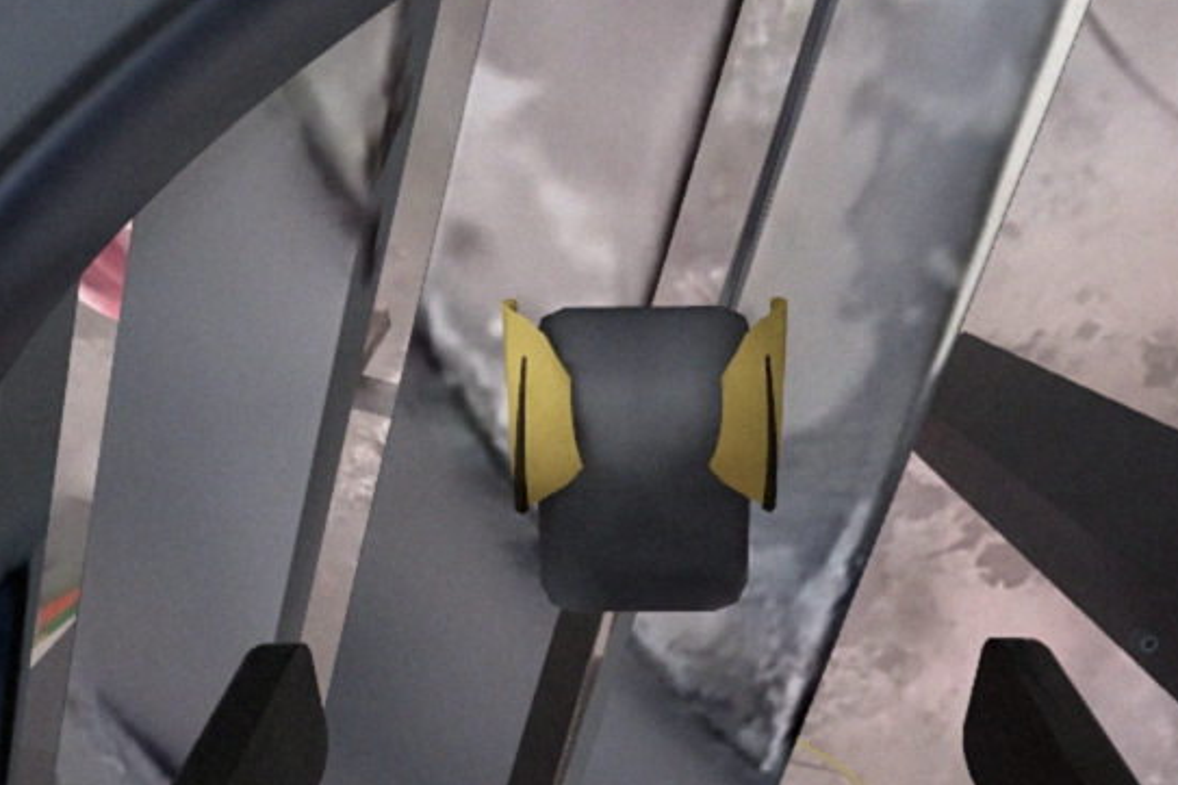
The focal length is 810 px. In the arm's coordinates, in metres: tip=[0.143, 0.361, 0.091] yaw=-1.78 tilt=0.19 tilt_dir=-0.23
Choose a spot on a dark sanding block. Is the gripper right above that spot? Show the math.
Dark sanding block: pixel (612, 384)
Going straight down, the gripper lands at: (633, 467)
Error right in the image ≈ -0.005 m
Error up in the image ≈ 0.019 m
Image right, in the arm's axes = (cos(yaw), sin(yaw)) = (cos(-1.78), sin(-1.78)) = (-0.208, -0.978)
Image up, in the arm's axes = (-sin(yaw), cos(yaw)) = (0.978, -0.208)
Move = error right · image right + error up · image up = -0.005 · (-0.208, -0.978) + 0.019 · (0.978, -0.208) = (0.020, 0.001) m
New position = tip + move = (0.143, 0.361) + (0.020, 0.001) = (0.163, 0.362) m
Length of the move = √(0.020² + 0.001²) = 0.02002 m
Lined up (within 0.02 m)? 0.02002 ≥ 0.02, so no
